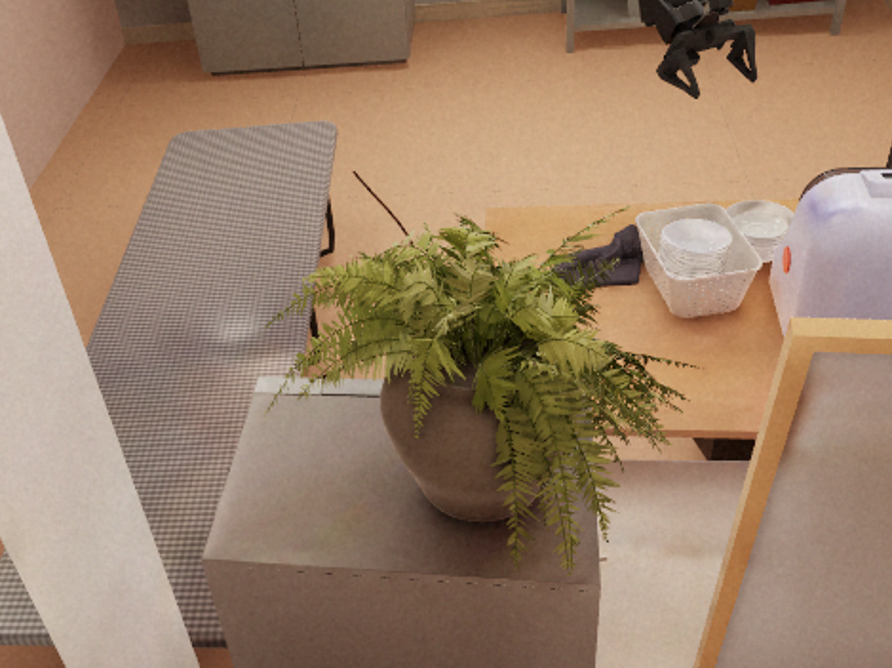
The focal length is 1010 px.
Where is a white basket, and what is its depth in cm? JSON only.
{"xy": [735, 290], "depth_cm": 160.7}
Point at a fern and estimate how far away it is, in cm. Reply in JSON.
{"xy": [512, 406], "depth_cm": 104.3}
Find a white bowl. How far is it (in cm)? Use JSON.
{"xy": [714, 236], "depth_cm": 165.4}
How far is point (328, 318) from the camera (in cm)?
299.7
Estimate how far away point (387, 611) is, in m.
1.171
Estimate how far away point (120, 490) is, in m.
1.405
